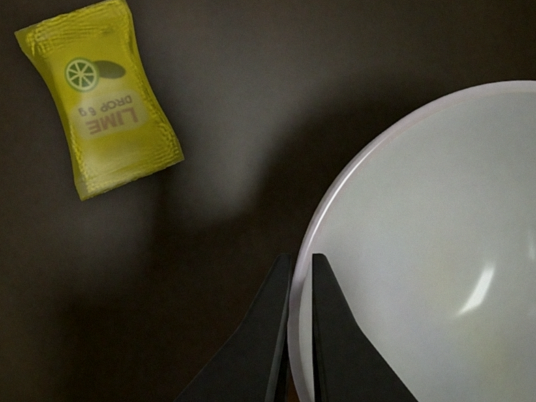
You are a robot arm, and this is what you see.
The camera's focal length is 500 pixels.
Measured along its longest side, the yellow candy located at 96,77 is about 2.4 inches.
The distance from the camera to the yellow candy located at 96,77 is 6.6 inches.
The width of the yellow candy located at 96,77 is 1.2 inches.
